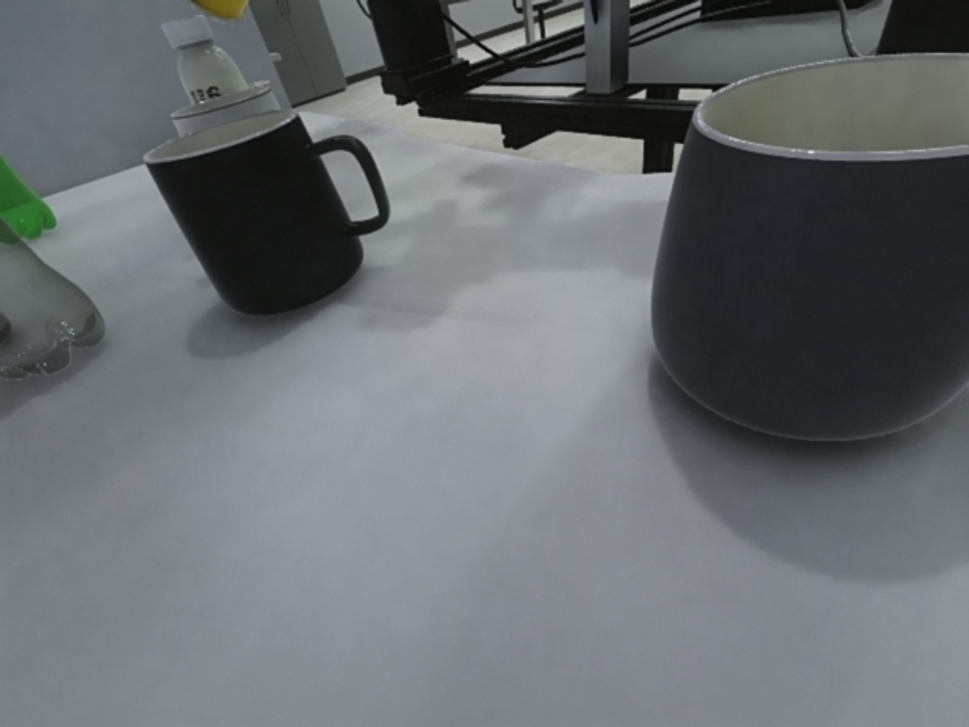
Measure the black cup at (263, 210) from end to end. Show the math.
Actual size ≈ 10.9 cm
Edge pixels: (190, 247), (372, 156)
Size in the image = √((372 − 190)² + (247 − 156)²) = 203 px
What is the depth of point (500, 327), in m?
0.214
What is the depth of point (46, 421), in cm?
22.7
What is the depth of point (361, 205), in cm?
38.1
